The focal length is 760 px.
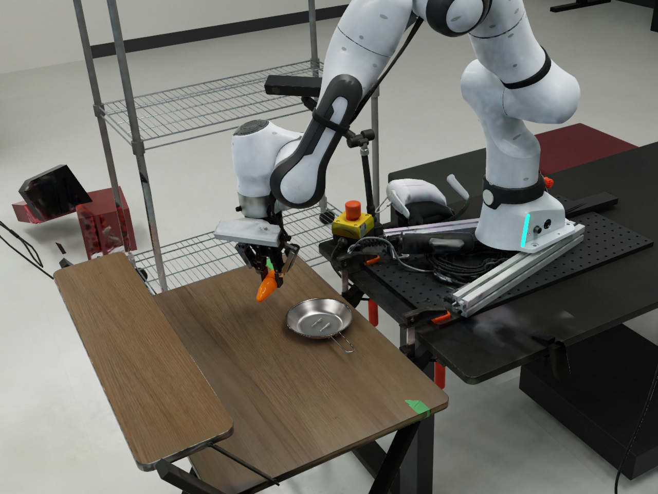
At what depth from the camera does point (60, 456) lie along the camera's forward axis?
223.8cm

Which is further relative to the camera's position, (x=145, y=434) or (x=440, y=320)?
(x=440, y=320)

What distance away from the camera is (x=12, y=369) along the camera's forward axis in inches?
102.77

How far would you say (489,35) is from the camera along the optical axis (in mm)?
1371

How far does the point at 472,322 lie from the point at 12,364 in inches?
70.75

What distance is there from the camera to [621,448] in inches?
78.49

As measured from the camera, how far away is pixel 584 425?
6.901 ft

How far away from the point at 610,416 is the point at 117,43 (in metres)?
1.738

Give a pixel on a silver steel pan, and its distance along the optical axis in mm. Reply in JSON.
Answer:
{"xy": [328, 307], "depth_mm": 1597}

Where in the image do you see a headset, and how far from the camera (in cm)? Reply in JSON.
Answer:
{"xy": [421, 196], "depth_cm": 182.9}

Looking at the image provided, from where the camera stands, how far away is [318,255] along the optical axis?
3187mm

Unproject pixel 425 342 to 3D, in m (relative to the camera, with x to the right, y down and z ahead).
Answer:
(0.188, 0.185, 1.476)

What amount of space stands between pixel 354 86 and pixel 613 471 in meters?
1.407

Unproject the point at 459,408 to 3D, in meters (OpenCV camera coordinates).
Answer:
(0.401, 0.496, 2.337)

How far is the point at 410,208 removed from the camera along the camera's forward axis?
1.814 m

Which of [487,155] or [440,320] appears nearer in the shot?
[440,320]

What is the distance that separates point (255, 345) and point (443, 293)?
410 mm

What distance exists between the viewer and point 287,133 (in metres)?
1.422

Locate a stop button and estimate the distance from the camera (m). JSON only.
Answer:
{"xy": [347, 224], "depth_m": 1.787}

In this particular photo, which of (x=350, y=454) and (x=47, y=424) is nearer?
(x=350, y=454)
